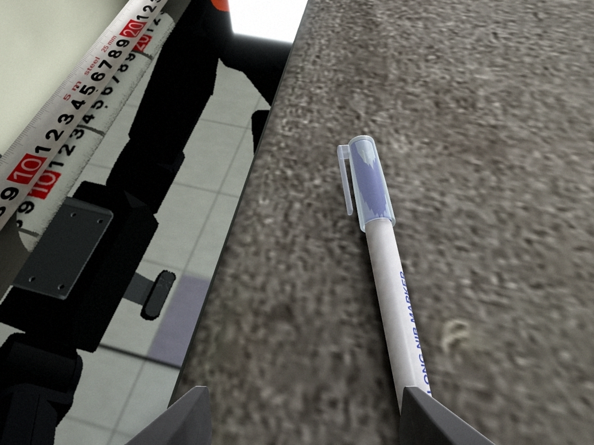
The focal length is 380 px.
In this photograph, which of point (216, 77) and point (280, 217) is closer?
point (280, 217)

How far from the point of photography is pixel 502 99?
19.1 centimetres

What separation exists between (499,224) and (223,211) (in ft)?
0.366

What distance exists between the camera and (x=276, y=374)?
12.7cm

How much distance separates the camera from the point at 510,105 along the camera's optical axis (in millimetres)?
189

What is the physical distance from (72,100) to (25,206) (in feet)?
0.182

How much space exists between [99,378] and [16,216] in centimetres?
7.7

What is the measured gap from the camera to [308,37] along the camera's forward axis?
0.215m

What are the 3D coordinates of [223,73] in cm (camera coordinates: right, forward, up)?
(-3.7, 19.4, 7.6)

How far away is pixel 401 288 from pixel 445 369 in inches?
1.19

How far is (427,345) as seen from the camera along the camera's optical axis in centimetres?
13.2

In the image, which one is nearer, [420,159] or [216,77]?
[420,159]

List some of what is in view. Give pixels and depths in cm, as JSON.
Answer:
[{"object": "marker cap", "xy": [366, 153], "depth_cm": 15.7}]

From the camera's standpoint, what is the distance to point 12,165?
0.156 m

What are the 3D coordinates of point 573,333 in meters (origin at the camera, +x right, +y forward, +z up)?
(0.097, 0.134, -0.039)

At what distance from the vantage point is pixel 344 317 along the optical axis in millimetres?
136

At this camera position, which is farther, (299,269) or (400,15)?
(400,15)

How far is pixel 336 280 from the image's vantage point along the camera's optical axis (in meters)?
0.143
